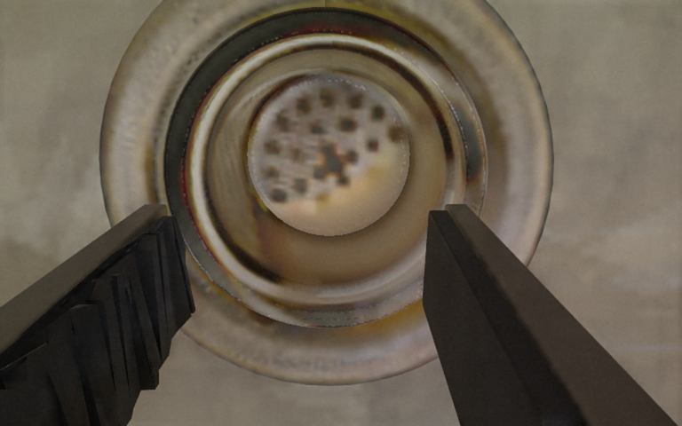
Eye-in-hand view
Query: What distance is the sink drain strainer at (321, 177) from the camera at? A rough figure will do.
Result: 0.15 metres
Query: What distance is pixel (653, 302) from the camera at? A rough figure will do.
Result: 0.12 metres
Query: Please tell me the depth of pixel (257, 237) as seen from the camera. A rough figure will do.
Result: 0.14 metres
